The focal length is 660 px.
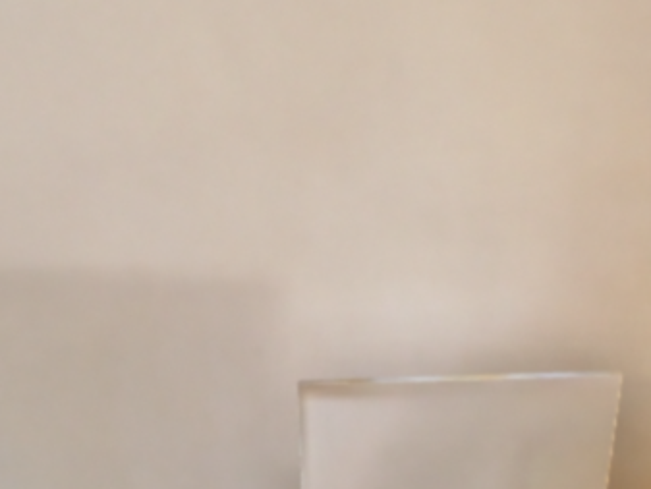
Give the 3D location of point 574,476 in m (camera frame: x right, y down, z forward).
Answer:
(0.033, 0.031, 0.083)

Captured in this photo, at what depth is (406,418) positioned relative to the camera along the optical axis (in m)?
0.082

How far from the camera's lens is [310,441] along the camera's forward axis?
83 millimetres

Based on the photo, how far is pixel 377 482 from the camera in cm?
8.5

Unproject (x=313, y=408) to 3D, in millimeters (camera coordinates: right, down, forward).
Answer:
(-1, 21, 82)

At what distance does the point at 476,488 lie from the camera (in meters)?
0.084

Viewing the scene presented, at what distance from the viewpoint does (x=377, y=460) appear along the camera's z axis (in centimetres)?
8.4

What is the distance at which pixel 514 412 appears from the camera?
8.1 cm

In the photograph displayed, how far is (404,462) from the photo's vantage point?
3.29 inches

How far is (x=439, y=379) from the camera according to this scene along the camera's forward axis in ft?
0.263

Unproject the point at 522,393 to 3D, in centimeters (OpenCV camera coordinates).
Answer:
(2.5, 1.9, 8.0)

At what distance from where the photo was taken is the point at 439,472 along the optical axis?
0.274 ft
